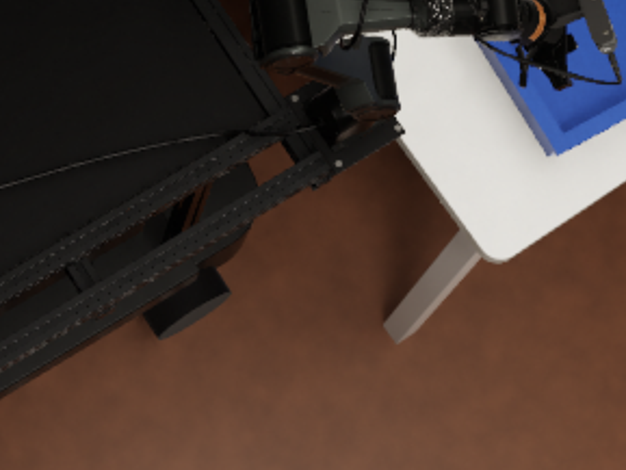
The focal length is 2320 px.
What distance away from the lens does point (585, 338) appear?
387.3 centimetres

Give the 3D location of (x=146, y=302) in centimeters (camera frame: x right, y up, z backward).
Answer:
(-25.3, -10.2, -352.8)

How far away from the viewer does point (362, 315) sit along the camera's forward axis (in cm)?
383.0

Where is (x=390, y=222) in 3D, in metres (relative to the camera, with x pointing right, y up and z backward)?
(0.129, 0.022, -3.876)

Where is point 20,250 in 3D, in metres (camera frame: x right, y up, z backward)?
(-0.377, -0.020, -2.985)

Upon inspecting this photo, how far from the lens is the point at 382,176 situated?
12.774ft

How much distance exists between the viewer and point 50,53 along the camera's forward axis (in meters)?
3.06

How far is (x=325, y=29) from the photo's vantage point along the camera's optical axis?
8.661 ft

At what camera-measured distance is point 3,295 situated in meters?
2.94

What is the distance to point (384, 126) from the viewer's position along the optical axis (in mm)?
3062

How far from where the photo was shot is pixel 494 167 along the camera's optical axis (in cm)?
312.8

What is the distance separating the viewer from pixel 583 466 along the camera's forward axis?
150.36 inches
